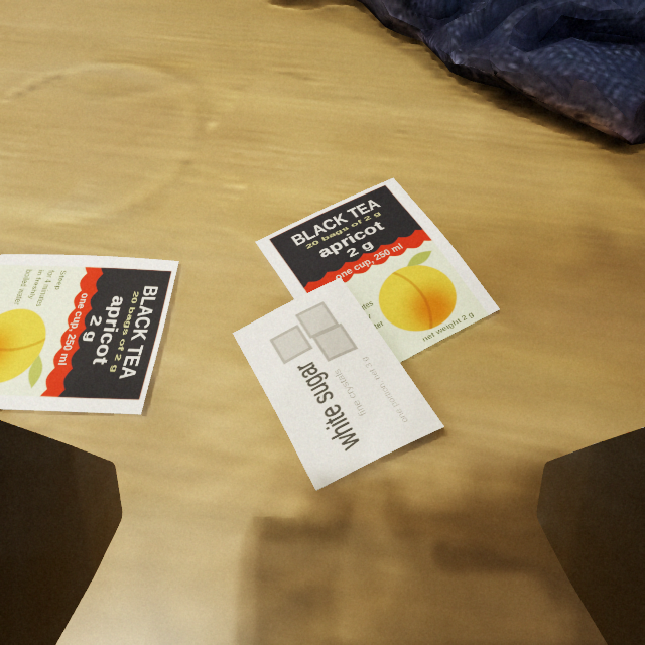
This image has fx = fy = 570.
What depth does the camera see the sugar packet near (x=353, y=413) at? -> 16.0 cm
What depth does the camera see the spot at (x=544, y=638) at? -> 13.5 cm
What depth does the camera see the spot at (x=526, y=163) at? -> 21.8 cm
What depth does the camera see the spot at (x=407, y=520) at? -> 15.0 cm
